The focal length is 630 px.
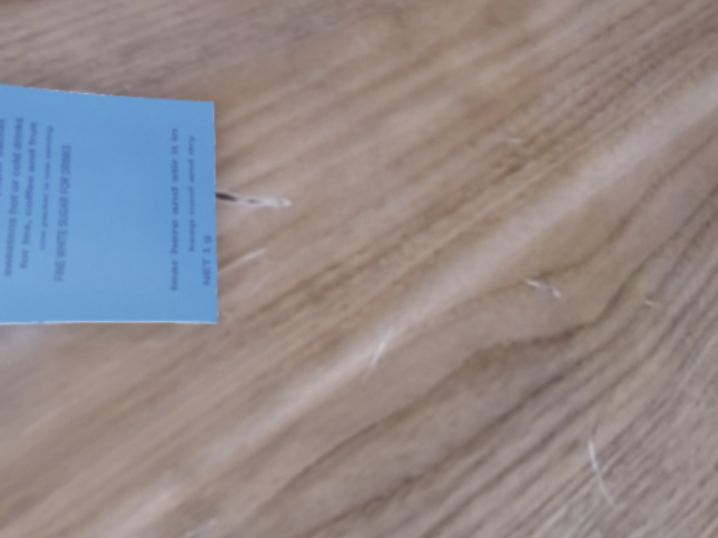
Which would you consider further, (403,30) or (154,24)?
(403,30)

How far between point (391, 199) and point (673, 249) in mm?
114

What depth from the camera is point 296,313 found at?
17.5 centimetres

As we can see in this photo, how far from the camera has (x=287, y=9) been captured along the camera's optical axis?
0.665ft

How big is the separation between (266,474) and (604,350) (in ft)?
0.394

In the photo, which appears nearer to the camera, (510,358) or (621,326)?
(510,358)

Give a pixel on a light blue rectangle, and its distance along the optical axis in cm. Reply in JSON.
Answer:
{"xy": [47, 174], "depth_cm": 15.4}

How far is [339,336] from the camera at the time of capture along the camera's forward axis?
179 mm

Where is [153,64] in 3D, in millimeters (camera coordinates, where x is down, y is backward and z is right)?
(-60, -179, -61)

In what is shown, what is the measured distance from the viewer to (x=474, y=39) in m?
0.232

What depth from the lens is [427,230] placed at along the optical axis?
20.0cm

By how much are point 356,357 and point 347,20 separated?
11.5 cm

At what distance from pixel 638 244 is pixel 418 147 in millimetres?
90

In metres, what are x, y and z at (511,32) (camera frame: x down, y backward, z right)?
(-0.091, -0.240, 0.058)

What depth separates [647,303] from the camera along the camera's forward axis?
0.747ft

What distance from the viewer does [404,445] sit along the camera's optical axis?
178 mm

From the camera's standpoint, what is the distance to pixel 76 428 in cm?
14.6

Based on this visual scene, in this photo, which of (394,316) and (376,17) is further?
(376,17)
